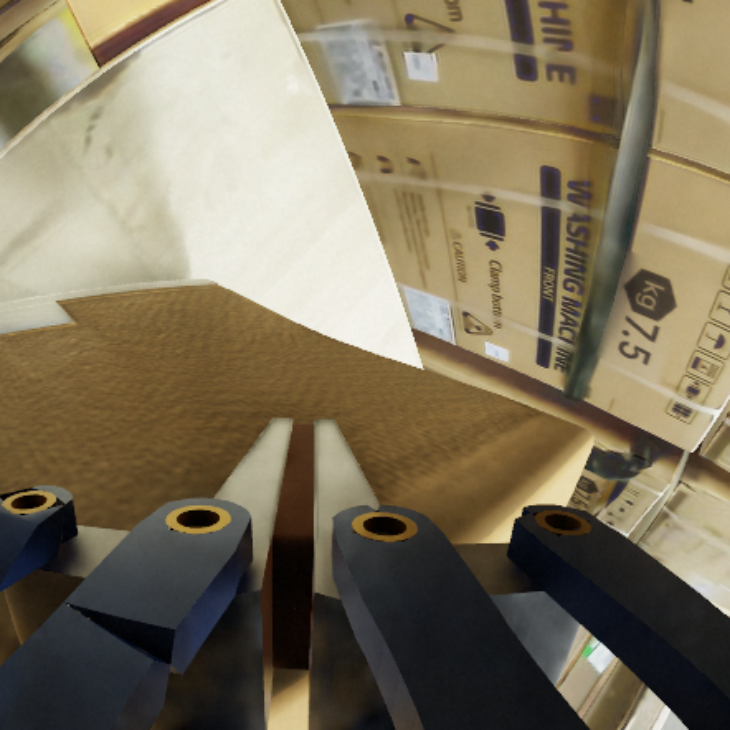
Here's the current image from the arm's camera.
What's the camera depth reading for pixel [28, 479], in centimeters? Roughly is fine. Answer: 8
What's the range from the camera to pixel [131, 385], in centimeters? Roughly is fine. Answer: 14
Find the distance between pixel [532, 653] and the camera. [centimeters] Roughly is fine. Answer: 4
